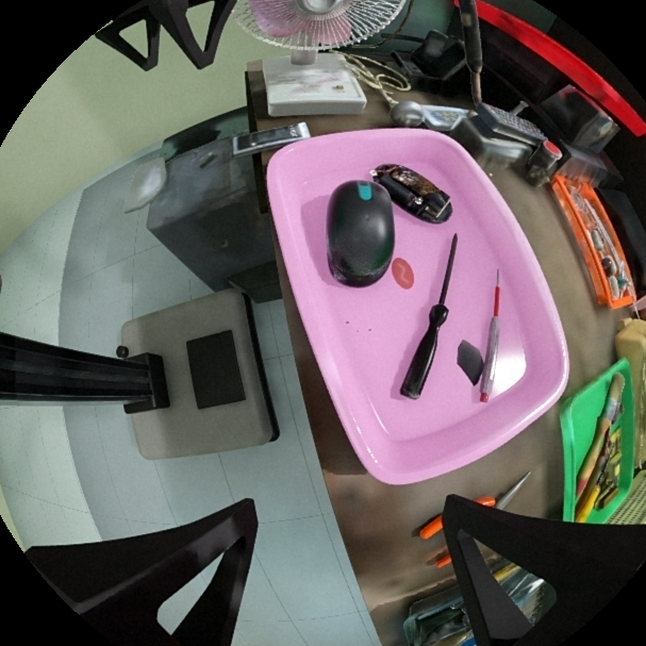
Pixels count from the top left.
Input: What's the planar correction from the current tool axis to the soldering iron at (474,68), in meters?
Output: right by 0.16 m, up by 0.38 m
Input: Say whether the black handled screwdriver at (419,373) is less than 0.2 m from the pincer tips. True or false?
Output: true
Input: Are my fingertips within 0.2 m of the wooden paint brush at (582,473)? True or false?
Output: false
Input: What's the approach distance from the fingertips to the white desk fan at (305,94), in meters?
Output: 0.18 m
Input: What two moves in the plane at right angles to the fingers would put the TCP in line with the white desk fan at (305,94), in meters?
Output: left by 0.04 m, up by 0.36 m
Input: Does the black computer mouse at (348,210) lie closer than 0.3 m to the tips of the claw? True or false?
Output: true
